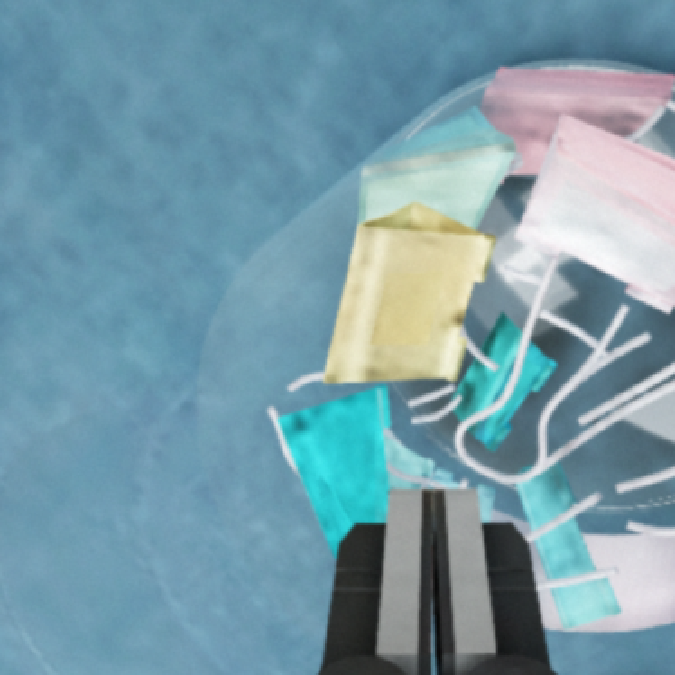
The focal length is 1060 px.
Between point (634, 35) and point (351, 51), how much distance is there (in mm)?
55

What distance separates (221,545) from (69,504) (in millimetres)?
46

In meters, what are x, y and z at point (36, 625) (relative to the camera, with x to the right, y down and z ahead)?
(-0.088, 0.085, 0.325)

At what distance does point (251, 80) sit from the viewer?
21.8cm

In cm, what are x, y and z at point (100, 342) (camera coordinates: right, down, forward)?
(-5.8, 0.1, 26.6)

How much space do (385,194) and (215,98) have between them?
0.062 metres

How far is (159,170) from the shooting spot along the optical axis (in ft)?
0.776

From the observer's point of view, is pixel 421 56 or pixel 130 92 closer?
pixel 421 56

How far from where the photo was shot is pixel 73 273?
259 mm

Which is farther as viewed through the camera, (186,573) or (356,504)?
(186,573)

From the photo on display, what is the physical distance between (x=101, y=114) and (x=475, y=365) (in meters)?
0.101

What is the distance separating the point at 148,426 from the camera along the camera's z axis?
0.272 m

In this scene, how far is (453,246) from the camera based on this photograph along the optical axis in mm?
163

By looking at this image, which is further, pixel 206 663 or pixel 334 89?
pixel 206 663

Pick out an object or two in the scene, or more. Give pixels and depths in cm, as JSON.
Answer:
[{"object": "yellow binder clip", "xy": [387, 338], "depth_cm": 17.6}]

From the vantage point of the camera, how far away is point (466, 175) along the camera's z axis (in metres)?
0.166

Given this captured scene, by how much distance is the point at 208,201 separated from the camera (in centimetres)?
23.5

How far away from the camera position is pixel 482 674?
0.409 ft
